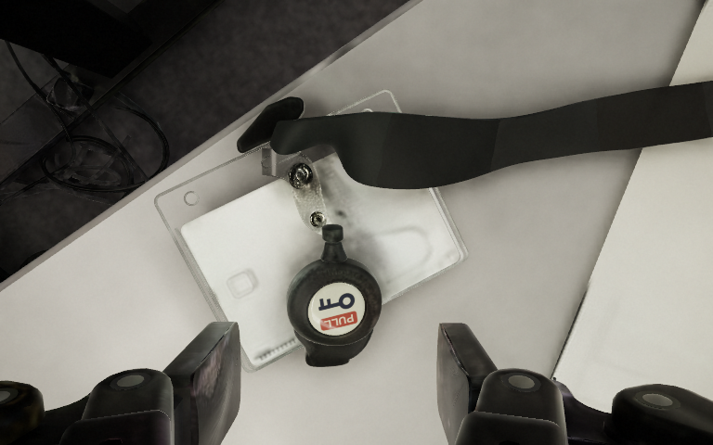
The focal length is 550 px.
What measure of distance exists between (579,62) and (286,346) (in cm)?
14.3

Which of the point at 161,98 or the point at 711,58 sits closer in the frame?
the point at 711,58

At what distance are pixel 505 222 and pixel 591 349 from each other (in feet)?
0.186

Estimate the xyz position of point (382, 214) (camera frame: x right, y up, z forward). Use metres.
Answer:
(0.009, 0.003, 0.192)

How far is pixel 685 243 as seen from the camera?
198mm

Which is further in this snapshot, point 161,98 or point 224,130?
point 161,98

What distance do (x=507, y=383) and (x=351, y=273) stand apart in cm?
9.1

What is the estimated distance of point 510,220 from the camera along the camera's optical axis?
0.655 feet

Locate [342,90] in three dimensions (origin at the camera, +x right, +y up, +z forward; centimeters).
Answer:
(-0.5, 4.7, 19.5)

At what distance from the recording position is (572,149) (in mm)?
190

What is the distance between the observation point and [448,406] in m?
0.115

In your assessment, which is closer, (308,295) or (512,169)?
(308,295)

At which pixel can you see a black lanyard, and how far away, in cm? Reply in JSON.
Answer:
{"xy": [408, 163], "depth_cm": 17.8}

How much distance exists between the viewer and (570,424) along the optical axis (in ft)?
0.281

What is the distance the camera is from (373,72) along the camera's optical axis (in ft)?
0.636

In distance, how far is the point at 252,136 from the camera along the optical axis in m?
0.182

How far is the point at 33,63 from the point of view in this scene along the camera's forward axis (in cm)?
91.6

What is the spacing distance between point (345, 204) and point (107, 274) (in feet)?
0.300
